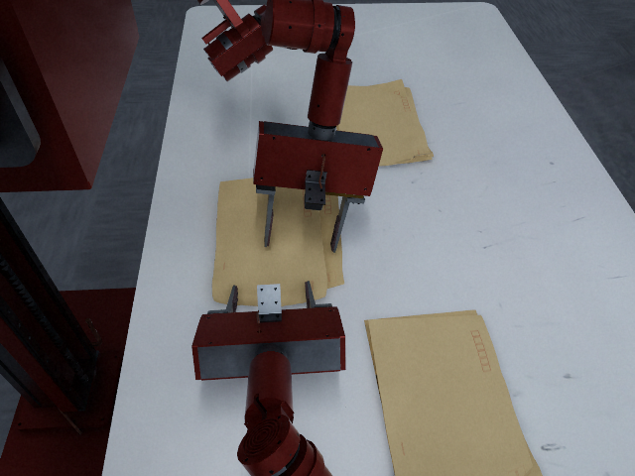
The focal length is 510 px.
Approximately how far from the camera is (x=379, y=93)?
3.443ft

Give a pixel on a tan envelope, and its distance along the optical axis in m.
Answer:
(438, 406), 0.621 m

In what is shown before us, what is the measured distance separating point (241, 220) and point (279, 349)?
304 millimetres

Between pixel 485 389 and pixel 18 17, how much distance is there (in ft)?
2.008

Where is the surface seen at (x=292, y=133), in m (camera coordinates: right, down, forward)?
(-0.033, -0.135, 0.658)

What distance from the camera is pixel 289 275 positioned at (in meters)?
0.737

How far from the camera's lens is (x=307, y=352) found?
549 mm

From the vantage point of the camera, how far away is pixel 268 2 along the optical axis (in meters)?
0.574

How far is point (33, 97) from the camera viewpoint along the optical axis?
0.419 m

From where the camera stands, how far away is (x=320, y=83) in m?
0.617

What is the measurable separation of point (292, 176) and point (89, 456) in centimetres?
78.9

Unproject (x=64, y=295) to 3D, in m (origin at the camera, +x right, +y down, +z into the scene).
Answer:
(-0.652, 0.147, 1.318)

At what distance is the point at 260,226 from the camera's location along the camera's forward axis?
0.788 m

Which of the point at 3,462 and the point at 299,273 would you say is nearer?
the point at 299,273

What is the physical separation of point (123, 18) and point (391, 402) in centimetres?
57.2

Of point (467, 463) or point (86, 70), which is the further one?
point (467, 463)

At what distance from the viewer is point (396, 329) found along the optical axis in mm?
689

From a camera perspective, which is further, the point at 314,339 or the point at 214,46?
the point at 214,46
